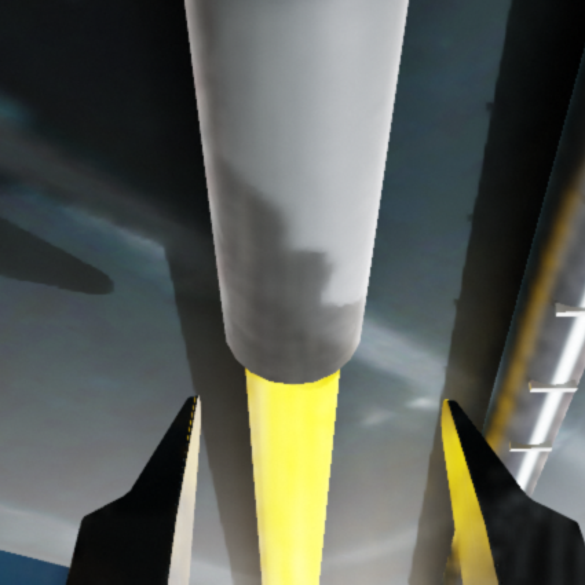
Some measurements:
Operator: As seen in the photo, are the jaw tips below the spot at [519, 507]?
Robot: no
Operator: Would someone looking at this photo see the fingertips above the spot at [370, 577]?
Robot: yes
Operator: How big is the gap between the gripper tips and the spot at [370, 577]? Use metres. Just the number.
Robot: 0.164
